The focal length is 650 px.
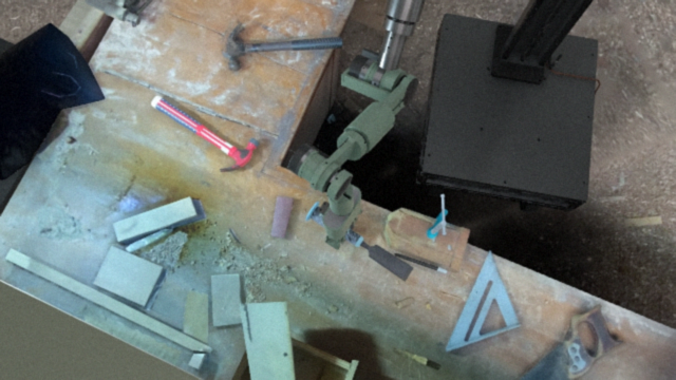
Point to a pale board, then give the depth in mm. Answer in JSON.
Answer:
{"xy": [279, 365], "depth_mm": 1347}

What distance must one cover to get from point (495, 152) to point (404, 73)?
836 mm

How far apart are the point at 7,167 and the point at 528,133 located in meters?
1.511

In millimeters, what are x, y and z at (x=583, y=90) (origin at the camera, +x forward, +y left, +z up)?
(2149, -812, 330)

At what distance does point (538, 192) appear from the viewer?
2.046m

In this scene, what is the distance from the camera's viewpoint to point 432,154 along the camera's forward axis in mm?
2064

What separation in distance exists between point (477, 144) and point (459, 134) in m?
0.065

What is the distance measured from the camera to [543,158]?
207.7 cm

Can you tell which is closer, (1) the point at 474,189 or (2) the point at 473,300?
(2) the point at 473,300

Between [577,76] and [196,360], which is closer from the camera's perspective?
[196,360]

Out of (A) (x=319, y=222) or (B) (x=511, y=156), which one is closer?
(A) (x=319, y=222)

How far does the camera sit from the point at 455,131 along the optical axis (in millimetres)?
2089

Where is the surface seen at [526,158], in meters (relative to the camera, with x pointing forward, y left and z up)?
(2.074, -0.602, 0.099)

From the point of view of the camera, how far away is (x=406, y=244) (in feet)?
4.958

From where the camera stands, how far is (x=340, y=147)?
1167 mm

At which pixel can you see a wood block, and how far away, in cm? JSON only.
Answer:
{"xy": [438, 253], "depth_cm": 150.4}

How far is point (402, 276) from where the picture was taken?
1.443m

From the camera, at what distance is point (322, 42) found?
1.652 meters

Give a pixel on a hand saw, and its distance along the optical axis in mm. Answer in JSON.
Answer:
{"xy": [559, 362], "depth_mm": 1477}

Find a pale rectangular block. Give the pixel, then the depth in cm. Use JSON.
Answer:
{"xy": [175, 210], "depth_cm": 152.2}

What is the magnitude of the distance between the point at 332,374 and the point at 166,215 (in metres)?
0.527

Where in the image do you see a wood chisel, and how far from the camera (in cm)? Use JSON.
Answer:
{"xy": [383, 258], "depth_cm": 145.1}
